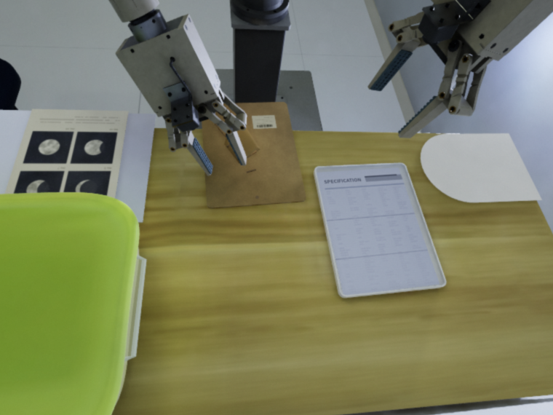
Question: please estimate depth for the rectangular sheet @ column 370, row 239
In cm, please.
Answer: About 51.3 centimetres.

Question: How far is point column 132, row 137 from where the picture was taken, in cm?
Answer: About 56.0 centimetres.

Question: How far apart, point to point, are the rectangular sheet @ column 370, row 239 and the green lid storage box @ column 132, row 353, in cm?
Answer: About 35.5 centimetres.

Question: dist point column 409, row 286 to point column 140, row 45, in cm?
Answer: About 45.9 centimetres.

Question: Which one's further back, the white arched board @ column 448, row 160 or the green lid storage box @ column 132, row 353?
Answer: The white arched board.

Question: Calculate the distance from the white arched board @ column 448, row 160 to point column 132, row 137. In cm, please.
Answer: About 55.8 centimetres.

